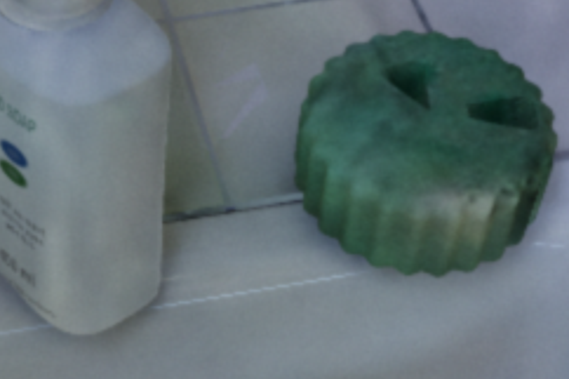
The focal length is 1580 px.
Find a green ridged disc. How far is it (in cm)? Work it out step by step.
Location: (403, 116)
Opposite edges: (298, 124), (547, 182)
Size in the image = √((547 - 298)² + (182 - 124)²) = 256 px
True size ≈ 9.6 cm
Depth = focal length × true size / size in the image = 1580 × 9.6 / 256 = 59.2 cm
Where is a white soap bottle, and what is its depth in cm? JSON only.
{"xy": [62, 130], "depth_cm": 49.2}
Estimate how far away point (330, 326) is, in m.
0.63
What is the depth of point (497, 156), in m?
0.59
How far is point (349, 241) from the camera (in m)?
0.60
